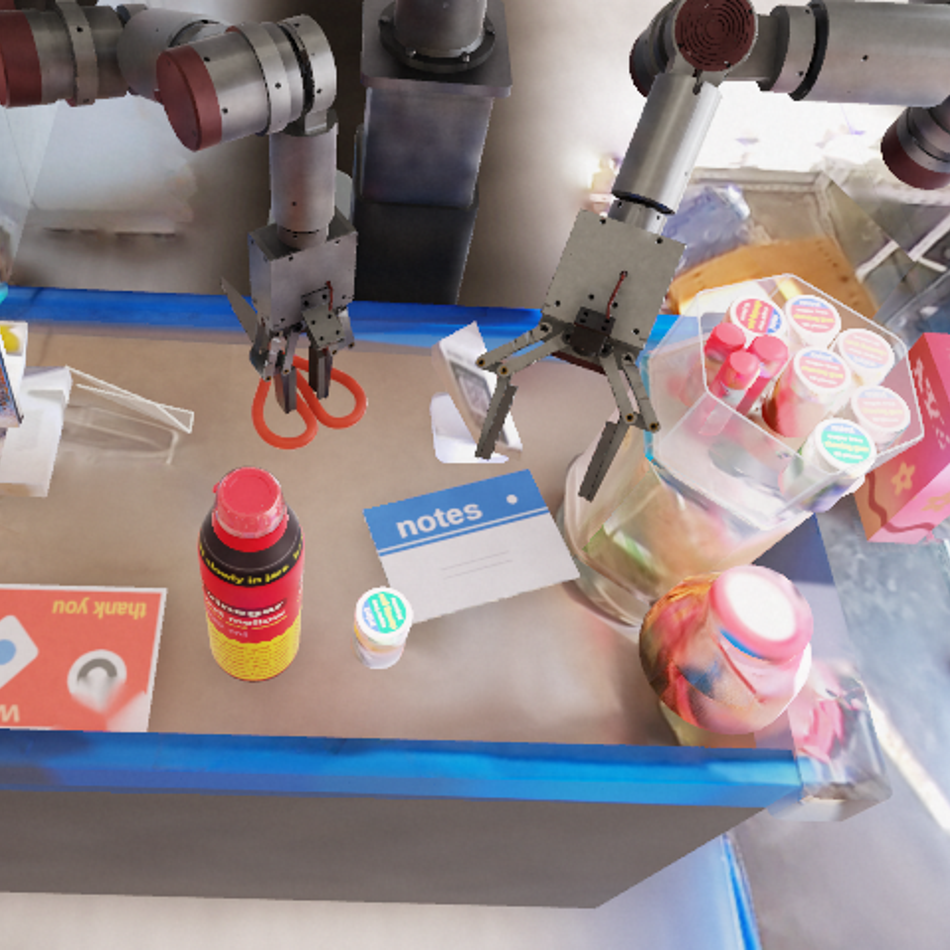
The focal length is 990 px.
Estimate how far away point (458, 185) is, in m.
1.233
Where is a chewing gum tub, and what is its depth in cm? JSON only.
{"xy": [850, 446], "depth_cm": 79.6}
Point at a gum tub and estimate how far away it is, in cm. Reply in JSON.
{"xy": [790, 406], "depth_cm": 85.6}
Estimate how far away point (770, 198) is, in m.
2.093
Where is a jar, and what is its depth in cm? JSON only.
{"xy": [762, 697], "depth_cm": 86.9}
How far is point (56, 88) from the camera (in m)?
0.818
